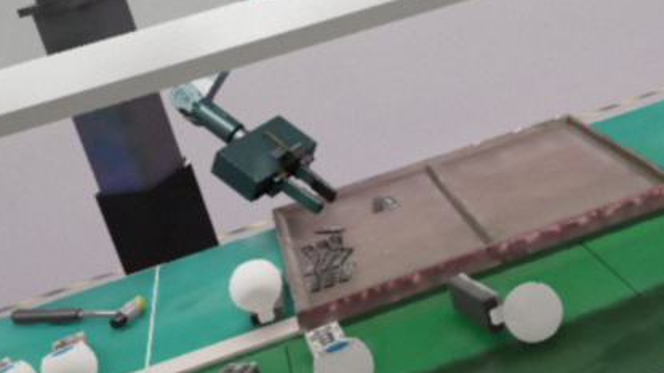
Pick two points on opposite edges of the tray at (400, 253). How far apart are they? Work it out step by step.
Real span ≈ 54.7 cm
Edge pixels: (286, 271), (633, 150)
Apparent span = sqrt((633 - 286)^2 + (271 - 150)^2) = 367 px
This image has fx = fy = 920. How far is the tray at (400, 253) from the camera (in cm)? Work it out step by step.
Depth = focal length * real span / apparent span = 920 * 54.7 / 367 = 137.1 cm
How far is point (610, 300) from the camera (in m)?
1.06
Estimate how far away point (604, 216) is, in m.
1.22
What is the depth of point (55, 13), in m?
1.60
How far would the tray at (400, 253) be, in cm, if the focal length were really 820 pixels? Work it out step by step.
Depth = focal length * real span / apparent span = 820 * 54.7 / 367 = 122.2 cm
